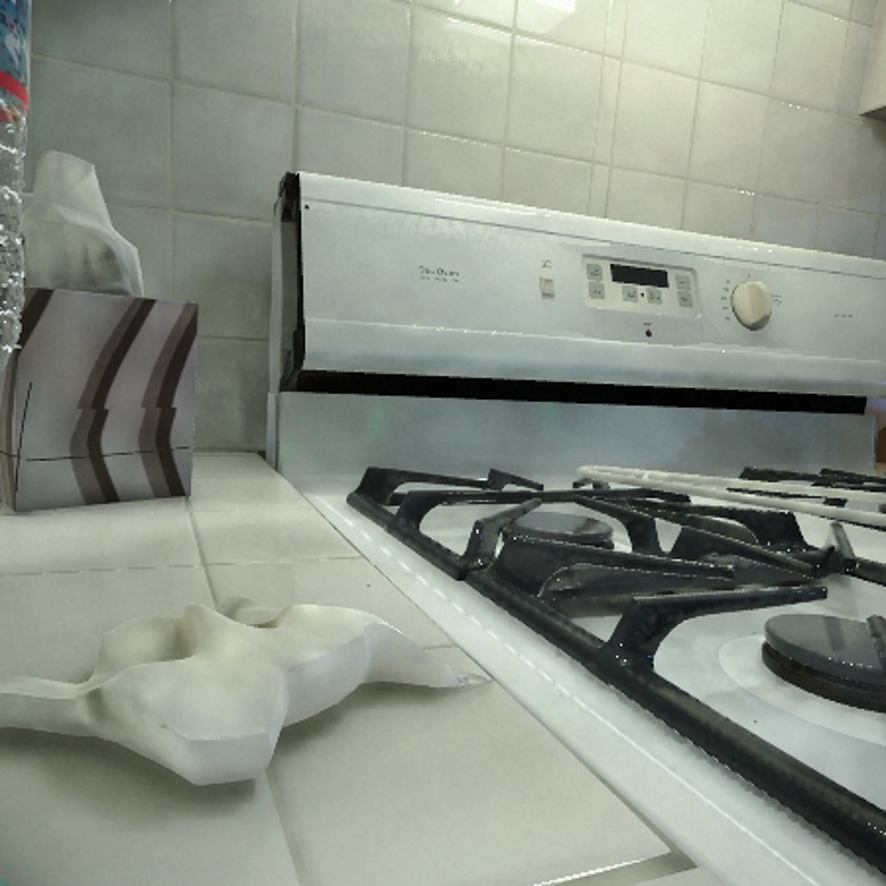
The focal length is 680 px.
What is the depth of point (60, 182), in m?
0.407
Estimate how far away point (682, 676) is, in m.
0.289
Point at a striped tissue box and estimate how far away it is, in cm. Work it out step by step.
Pixel: (105, 371)
Edges: (80, 505), (87, 291)
Size in the image = √((87 - 80)² + (505 - 291)²) = 214 px
Real size ≈ 12.8 cm
Depth = focal length × real size / size in the image = 680 × 12.8 / 214 = 40.7 cm
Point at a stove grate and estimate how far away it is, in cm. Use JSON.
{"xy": [371, 499], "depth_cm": 54.5}
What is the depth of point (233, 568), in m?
0.321
